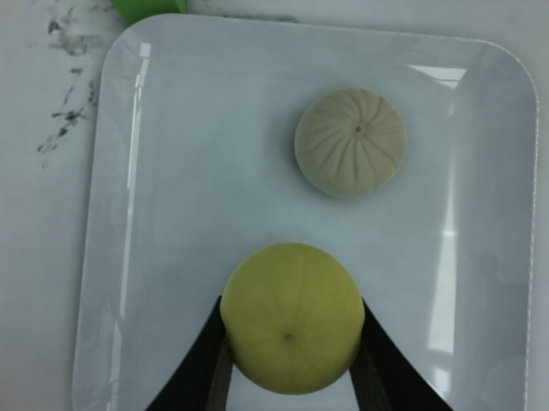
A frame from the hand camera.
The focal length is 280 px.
- What translation, sideways and vertical only, points the jaws at the beige steamed bun near x=338, y=149?
- 21 mm right and 56 mm up
- Project the fingertip-to-beige steamed bun near x=338, y=149 vector onto the approach axis: how long is it?
- 39 mm
